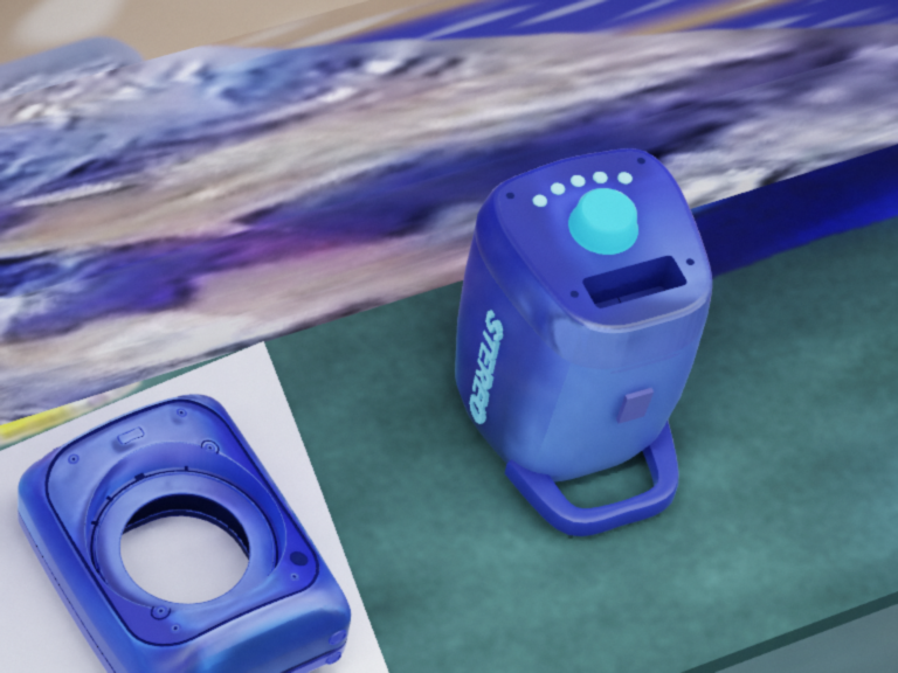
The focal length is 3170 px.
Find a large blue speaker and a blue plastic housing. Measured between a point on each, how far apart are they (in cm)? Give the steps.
Large blue speaker: pixel (553, 390), depth ≈ 233.8 cm
Blue plastic housing: pixel (149, 446), depth ≈ 233.2 cm
Offset in the image plane ≈ 30.1 cm
Depth offset = 233.8 - 233.2 = 0.6 cm
Distance = √(offset in the image plane² + depth offset²) = √(30.1² + 0.6²) = 30.1 cm
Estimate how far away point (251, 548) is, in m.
2.328
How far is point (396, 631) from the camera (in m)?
2.370
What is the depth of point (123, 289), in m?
2.421
